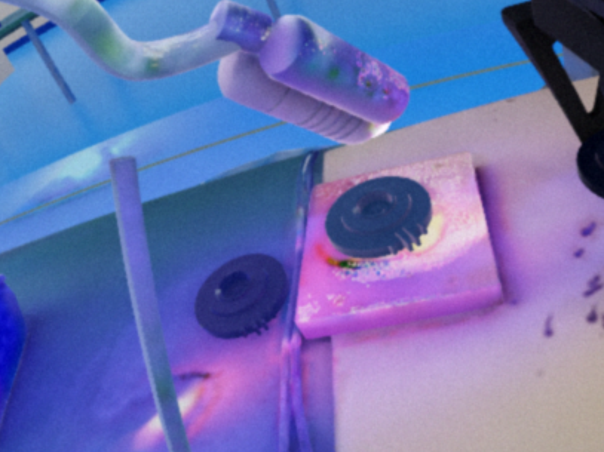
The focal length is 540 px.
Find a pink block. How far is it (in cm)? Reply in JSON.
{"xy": [416, 277], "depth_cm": 23.4}
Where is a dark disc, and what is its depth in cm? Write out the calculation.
Pixel: (367, 205)
Edge pixels: (325, 227), (433, 207)
Apparent span = √((433 - 325)² + (227 - 207)²) = 110 px
Actual span ≈ 5.4 cm
Depth = focal length × actual span / apparent span = 540 × 5.4 / 110 = 26.5 cm
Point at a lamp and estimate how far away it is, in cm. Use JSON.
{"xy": [328, 100], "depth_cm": 15.6}
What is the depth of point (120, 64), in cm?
12.5
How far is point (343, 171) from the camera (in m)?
0.329
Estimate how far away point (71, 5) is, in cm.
10.5
